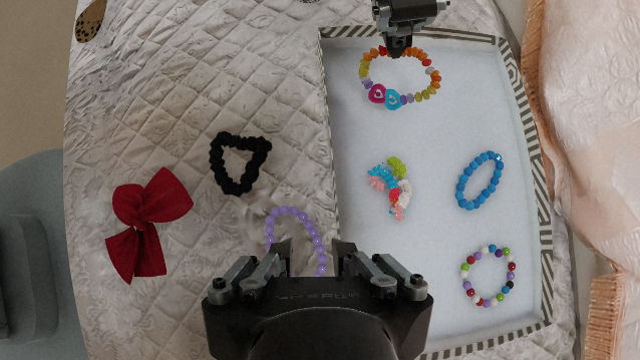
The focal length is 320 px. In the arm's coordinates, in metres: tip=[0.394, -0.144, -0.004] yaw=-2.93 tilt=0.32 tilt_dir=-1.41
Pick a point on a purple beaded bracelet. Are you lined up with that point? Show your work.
Purple beaded bracelet: at (321, 268)
Where the gripper would land: (308, 242)
Error right in the image ~ 0.012 m
Error up in the image ~ -0.025 m
Image right, in the arm's axes = (cos(yaw), sin(yaw)) = (cos(-2.93), sin(-2.93)) = (-0.978, -0.210)
Image up, in the arm's axes = (-sin(yaw), cos(yaw)) = (0.210, -0.978)
Move = error right * image right + error up * image up = 0.012 * (-0.978, -0.210) + (-0.025) * (0.210, -0.978) = (-0.017, 0.022) m
Goal = tip + move = (0.394, -0.144) + (-0.017, 0.022) = (0.377, -0.122) m
Distance to move = sqrt((-0.017)**2 + 0.022**2) = 0.028 m
Lined up (within 0.02 m)? 0.028 >= 0.02, so no
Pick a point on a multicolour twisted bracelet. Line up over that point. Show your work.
Multicolour twisted bracelet: at (397, 203)
Where the gripper would land: (308, 242)
Error right in the image ~ 0.085 m
Error up in the image ~ 0.035 m
Image right, in the arm's axes = (cos(yaw), sin(yaw)) = (cos(-2.93), sin(-2.93)) = (-0.978, -0.210)
Image up, in the arm's axes = (-sin(yaw), cos(yaw)) = (0.210, -0.978)
Move = error right * image right + error up * image up = 0.085 * (-0.978, -0.210) + 0.035 * (0.210, -0.978) = (-0.076, -0.052) m
Goal = tip + move = (0.394, -0.144) + (-0.076, -0.052) = (0.318, -0.196) m
Distance to move = sqrt((-0.076)**2 + (-0.052)**2) = 0.092 m
Lined up already (within 0.02 m)? 0.092 >= 0.02, so no
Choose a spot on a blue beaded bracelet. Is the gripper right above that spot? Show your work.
Blue beaded bracelet: at (478, 160)
Where the gripper would land: (308, 242)
Error right in the image ~ 0.183 m
Error up in the image ~ 0.080 m
Image right, in the arm's axes = (cos(yaw), sin(yaw)) = (cos(-2.93), sin(-2.93)) = (-0.978, -0.210)
Image up, in the arm's axes = (-sin(yaw), cos(yaw)) = (0.210, -0.978)
Move = error right * image right + error up * image up = 0.183 * (-0.978, -0.210) + 0.080 * (0.210, -0.978) = (-0.162, -0.117) m
Goal = tip + move = (0.394, -0.144) + (-0.162, -0.117) = (0.232, -0.261) m
Distance to move = sqrt((-0.162)**2 + (-0.117)**2) = 0.200 m
Lined up (within 0.02 m)? 0.200 >= 0.02, so no
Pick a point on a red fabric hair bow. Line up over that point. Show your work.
Red fabric hair bow: at (138, 244)
Where the gripper would land: (308, 242)
Error right in the image ~ -0.168 m
Error up in the image ~ -0.003 m
Image right, in the arm's axes = (cos(yaw), sin(yaw)) = (cos(-2.93), sin(-2.93)) = (-0.978, -0.210)
Image up, in the arm's axes = (-sin(yaw), cos(yaw)) = (0.210, -0.978)
Move = error right * image right + error up * image up = -0.168 * (-0.978, -0.210) + (-0.003) * (0.210, -0.978) = (0.164, 0.038) m
Goal = tip + move = (0.394, -0.144) + (0.164, 0.038) = (0.558, -0.106) m
Distance to move = sqrt(0.164**2 + 0.038**2) = 0.168 m
Lined up already (within 0.02 m)? 0.168 >= 0.02, so no
